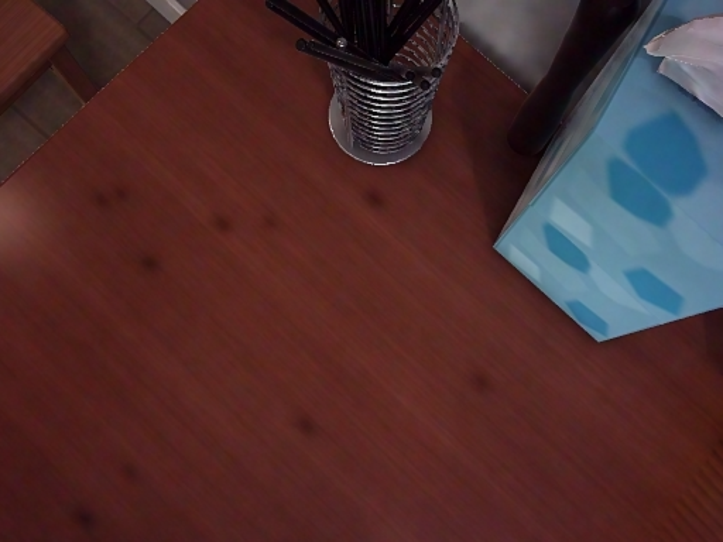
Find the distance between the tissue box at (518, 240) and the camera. 554 millimetres
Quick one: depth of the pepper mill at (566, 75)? 488 millimetres
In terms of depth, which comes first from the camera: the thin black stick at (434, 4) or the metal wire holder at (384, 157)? the thin black stick
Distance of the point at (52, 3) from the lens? 1448 millimetres
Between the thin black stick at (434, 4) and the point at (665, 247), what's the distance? 211 millimetres
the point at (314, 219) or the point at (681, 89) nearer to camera the point at (681, 89)
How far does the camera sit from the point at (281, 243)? 611 millimetres
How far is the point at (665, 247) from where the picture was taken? 394 millimetres
